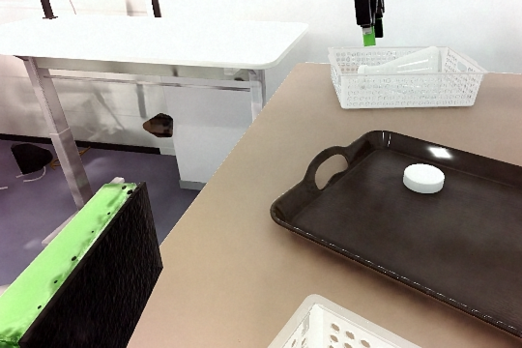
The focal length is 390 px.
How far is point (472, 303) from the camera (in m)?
0.368
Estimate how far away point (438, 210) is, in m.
0.489
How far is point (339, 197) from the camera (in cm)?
51.3
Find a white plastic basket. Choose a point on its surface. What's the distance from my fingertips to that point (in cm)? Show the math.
Where the fingertips would meet: at (344, 194), depth ≈ 9.7 cm
White plastic basket: at (378, 95), depth ≈ 76.8 cm
Forward = object depth − fingertip depth = 76.8 − 9.7 = 67.1 cm
Right of the fingertips ≈ 12.7 cm
Down from the fingertips ≈ -15.9 cm
Straight-line distance = √(forward² + right² + down²) = √(67.1² + 12.7² + (-15.9)²) = 70.1 cm
